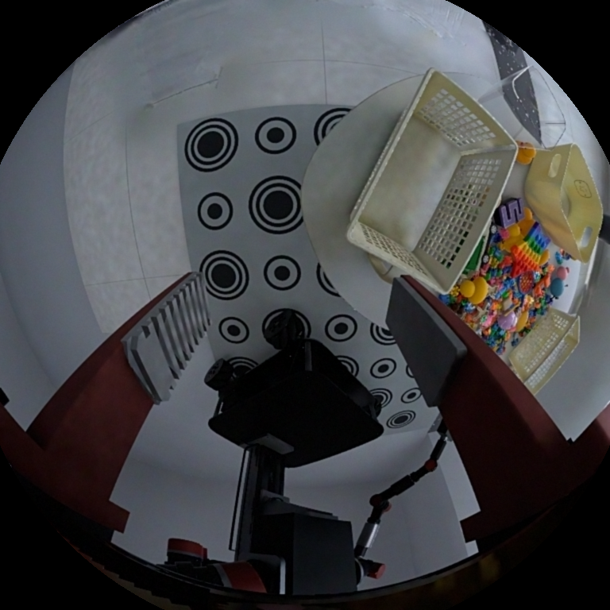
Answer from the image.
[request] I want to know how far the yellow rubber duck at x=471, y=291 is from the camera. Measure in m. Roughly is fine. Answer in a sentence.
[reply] Relative to the camera, the yellow rubber duck at x=471, y=291 sits at a depth of 0.33 m.
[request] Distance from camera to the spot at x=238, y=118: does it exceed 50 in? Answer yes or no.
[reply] No
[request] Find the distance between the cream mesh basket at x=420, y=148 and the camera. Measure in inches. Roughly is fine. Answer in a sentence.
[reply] The distance from the camera to the cream mesh basket at x=420, y=148 is 10 in.
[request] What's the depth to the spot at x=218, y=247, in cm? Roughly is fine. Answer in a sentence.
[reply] Measured from the camera, the spot at x=218, y=247 is 80 cm away.
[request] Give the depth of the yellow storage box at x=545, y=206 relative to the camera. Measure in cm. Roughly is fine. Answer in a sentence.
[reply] Measured from the camera, the yellow storage box at x=545, y=206 is 22 cm away.
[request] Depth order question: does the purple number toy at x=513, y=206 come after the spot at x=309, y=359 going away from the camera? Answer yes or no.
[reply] No
